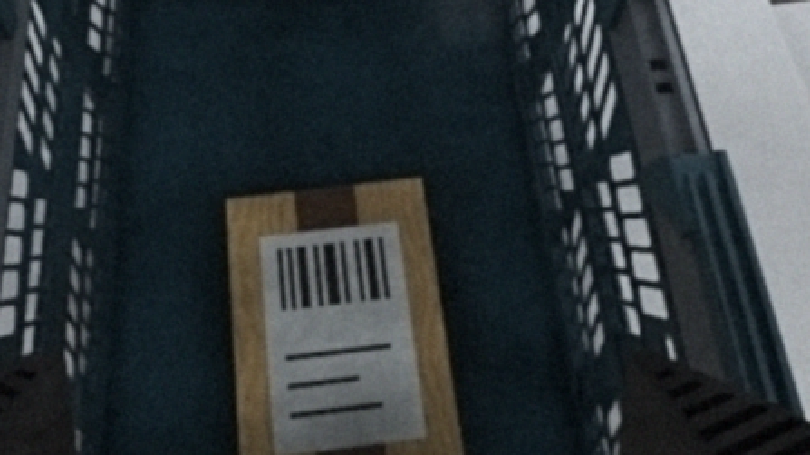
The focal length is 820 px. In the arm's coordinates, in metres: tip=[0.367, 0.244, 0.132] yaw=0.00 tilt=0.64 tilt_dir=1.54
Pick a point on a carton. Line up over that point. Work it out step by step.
Carton: at (394, 441)
Spot straight below the gripper: (353, 435)
Offset right in the image ≈ 0.015 m
Offset up in the image ≈ -0.002 m
Image right, in the arm's axes = (cos(yaw), sin(yaw)) = (cos(0.00), sin(0.00)) = (1.000, 0.000)
Image up, in the arm's axes = (-sin(yaw), cos(yaw)) = (0.000, 1.000)
Move = offset right × image right + offset up × image up = 0.015 × (1.000, 0.000) + (-0.002) × (0.000, 1.000) = (0.015, -0.002) m
Target = tip + move = (0.367, 0.244) + (0.015, -0.002) = (0.382, 0.242) m
Distance to move = √(0.015² + (-0.002)²) = 0.015 m
Lined up already (within 0.02 m)? 0.015 < 0.02, so yes
